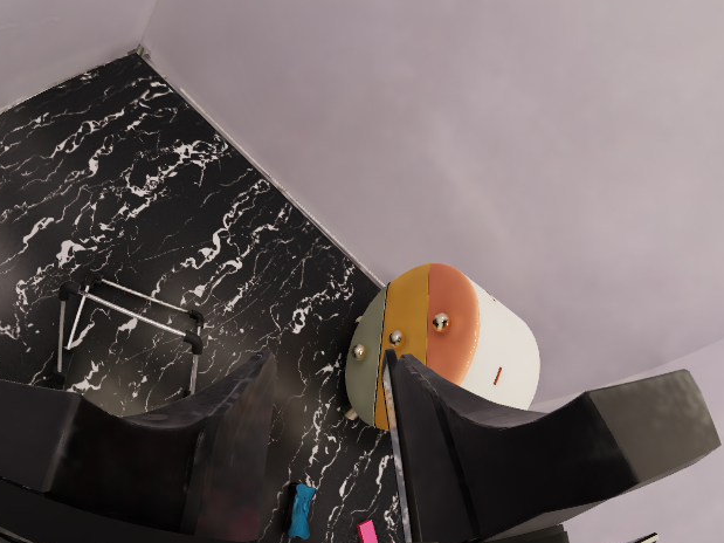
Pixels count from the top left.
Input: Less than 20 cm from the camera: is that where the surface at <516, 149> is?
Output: No
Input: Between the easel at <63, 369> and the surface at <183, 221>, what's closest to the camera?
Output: The easel at <63, 369> is in front.
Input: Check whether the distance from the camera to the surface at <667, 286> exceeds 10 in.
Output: Yes
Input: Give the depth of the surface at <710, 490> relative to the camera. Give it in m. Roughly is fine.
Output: 0.34 m from the camera.
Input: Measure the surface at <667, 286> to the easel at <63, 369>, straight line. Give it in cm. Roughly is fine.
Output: I'd say 89 cm.
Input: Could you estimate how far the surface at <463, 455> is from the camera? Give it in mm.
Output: About 75 mm.
